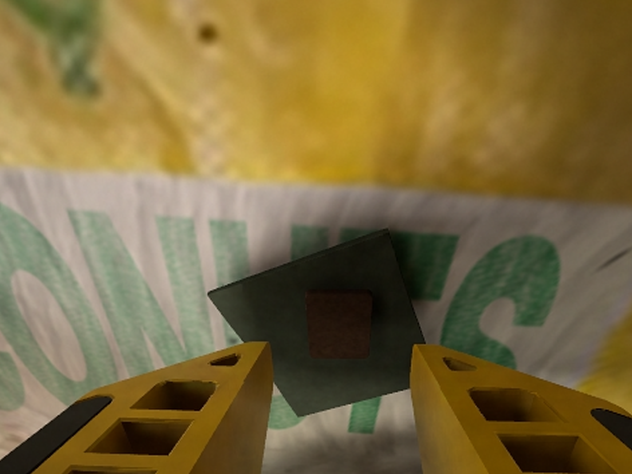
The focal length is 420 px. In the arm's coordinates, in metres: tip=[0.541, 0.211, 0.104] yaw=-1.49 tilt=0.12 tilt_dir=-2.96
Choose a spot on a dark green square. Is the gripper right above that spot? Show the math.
Dark green square: pixel (259, 319)
Going straight down, the gripper lands at: (338, 323)
Gap right in the picture: about -0.020 m
Gap up in the picture: about 0.000 m
Picture right, in the arm's axes = (cos(yaw), sin(yaw)) = (cos(-1.49), sin(-1.49)) = (0.081, -0.997)
Picture up, in the arm's axes = (-sin(yaw), cos(yaw)) = (0.997, 0.081)
Move = gap right * picture right + gap up * picture up = -0.020 * (0.081, -0.997) + 0.000 * (0.997, 0.081) = (-0.002, 0.020) m
Goal = tip + move = (0.541, 0.211) + (-0.002, 0.020) = (0.539, 0.231) m
Distance to move = sqrt((-0.002)^2 + 0.020^2) = 0.02010 m
Lined up (within 0.02 m)? 0.02010 >= 0.02, so no
